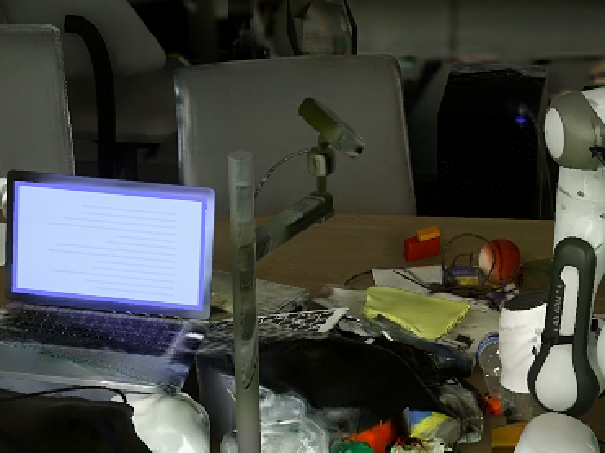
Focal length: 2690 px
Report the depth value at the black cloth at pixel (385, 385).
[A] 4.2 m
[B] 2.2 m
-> A
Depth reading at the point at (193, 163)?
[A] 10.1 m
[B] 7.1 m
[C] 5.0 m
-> C
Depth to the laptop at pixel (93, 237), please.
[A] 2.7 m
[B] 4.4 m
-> B
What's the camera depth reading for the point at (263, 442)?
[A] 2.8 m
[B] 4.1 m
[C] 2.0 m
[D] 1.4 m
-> B
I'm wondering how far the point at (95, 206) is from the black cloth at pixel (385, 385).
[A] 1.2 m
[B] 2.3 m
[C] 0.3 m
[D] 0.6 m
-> D
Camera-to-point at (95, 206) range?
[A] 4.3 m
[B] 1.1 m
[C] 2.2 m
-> A
